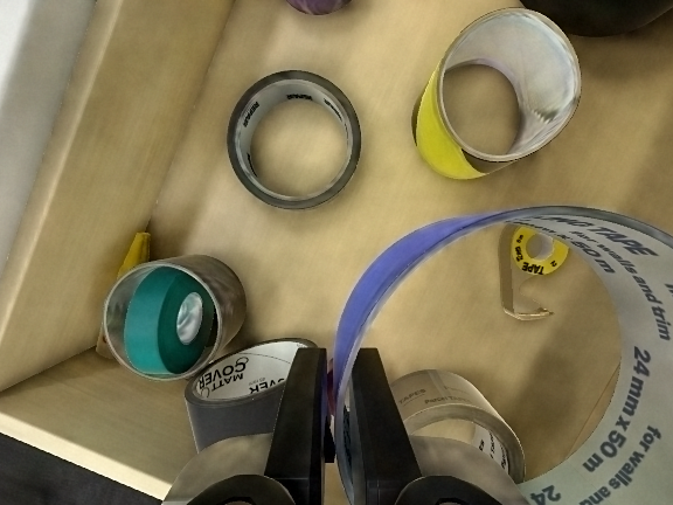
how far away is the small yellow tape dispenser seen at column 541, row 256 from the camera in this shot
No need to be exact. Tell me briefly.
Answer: Roughly 0.22 m.
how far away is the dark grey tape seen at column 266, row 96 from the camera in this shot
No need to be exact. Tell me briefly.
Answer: Roughly 0.20 m.
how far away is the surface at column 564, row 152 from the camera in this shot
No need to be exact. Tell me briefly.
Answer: Roughly 0.22 m.
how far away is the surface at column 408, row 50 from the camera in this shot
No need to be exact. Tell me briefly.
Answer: Roughly 0.21 m.
